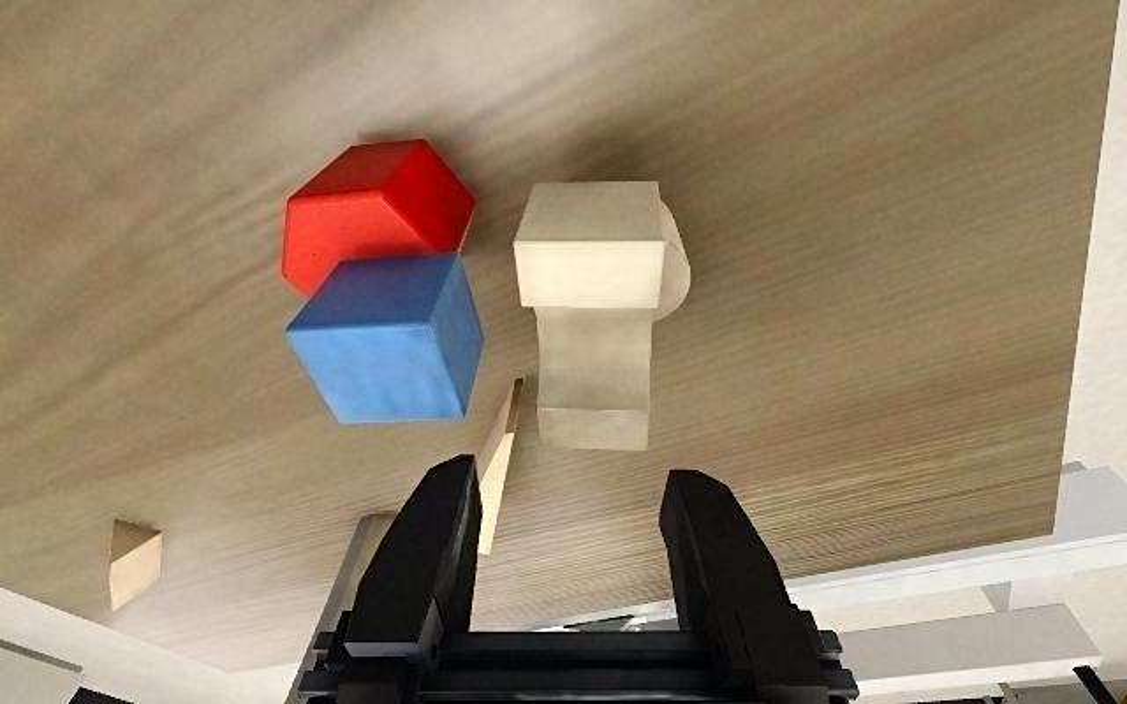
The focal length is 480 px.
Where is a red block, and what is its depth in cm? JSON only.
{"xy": [377, 210], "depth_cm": 10.9}
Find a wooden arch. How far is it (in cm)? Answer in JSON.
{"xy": [589, 287], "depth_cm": 9.7}
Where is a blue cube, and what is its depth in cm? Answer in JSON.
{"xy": [419, 337], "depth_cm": 9.5}
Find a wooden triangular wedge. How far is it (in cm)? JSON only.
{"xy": [490, 472], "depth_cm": 18.8}
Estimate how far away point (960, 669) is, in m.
0.40
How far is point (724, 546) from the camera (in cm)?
9.9
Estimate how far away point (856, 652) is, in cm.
44.0
